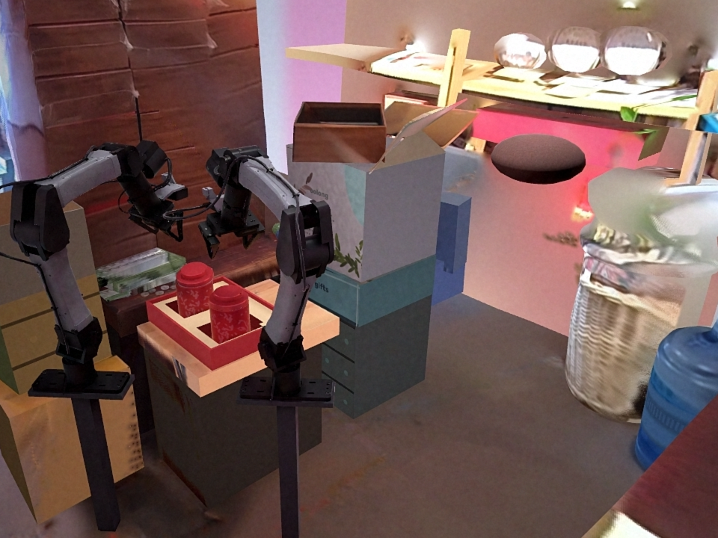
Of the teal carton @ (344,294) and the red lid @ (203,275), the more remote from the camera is the teal carton.
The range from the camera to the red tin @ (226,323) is 1.46 m.
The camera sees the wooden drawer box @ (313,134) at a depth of 1.64 m.
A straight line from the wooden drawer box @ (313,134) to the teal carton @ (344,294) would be 0.47 m long.
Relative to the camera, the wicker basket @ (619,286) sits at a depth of 1.80 m.
